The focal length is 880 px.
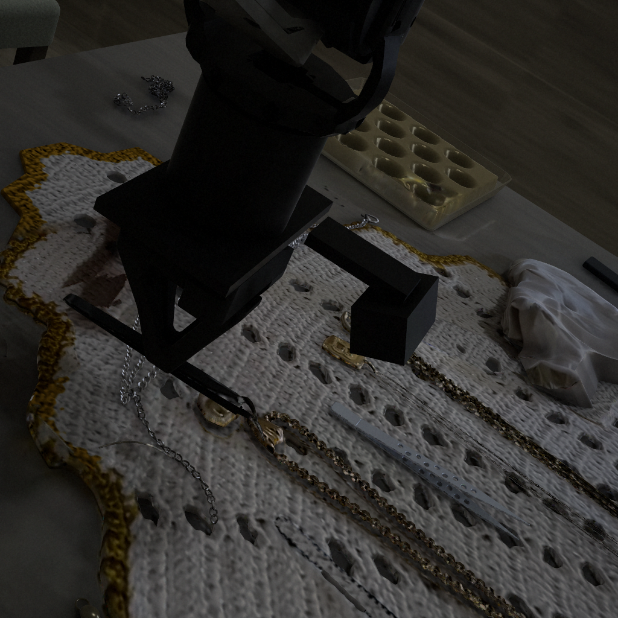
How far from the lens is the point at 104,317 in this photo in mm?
450

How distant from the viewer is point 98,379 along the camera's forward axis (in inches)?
19.62

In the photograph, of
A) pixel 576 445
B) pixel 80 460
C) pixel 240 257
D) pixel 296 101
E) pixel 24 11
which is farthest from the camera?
pixel 24 11

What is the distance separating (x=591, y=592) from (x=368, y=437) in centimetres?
16.2

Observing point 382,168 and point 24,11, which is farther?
point 24,11

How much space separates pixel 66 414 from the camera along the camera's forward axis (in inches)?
18.46

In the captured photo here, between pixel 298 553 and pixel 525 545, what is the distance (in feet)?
0.523

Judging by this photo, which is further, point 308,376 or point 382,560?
point 308,376

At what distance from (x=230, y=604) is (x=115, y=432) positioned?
0.371 ft

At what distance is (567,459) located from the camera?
2.069 feet

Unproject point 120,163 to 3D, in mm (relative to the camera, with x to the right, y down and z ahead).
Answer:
(-147, -113, 688)

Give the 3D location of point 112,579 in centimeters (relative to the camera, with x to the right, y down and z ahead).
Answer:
(-9.0, 12.4, 40.5)

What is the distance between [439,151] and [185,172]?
0.633 meters

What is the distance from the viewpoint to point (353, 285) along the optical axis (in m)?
0.693

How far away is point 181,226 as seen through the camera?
35.9 centimetres

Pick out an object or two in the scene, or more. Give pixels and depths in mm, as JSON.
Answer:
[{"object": "gold necklace", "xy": [268, 431], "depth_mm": 512}, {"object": "gold plastic tray", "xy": [440, 173], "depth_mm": 903}, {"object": "silver chain", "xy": [124, 396], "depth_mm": 491}, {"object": "white cloth", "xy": [563, 317], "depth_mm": 721}]

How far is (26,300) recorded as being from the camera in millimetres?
524

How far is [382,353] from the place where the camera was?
0.362m
